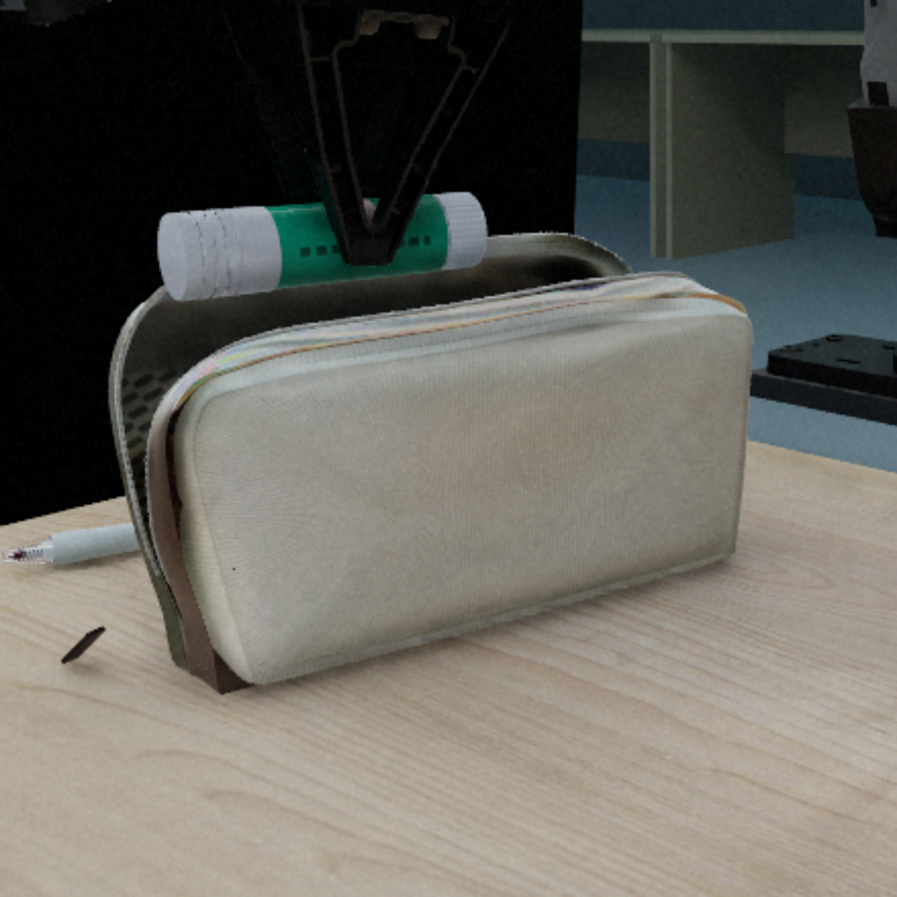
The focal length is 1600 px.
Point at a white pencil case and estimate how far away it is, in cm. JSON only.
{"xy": [411, 409], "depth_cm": 46.3}
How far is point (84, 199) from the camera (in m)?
1.679
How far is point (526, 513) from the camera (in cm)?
50.0
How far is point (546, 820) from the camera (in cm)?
39.0
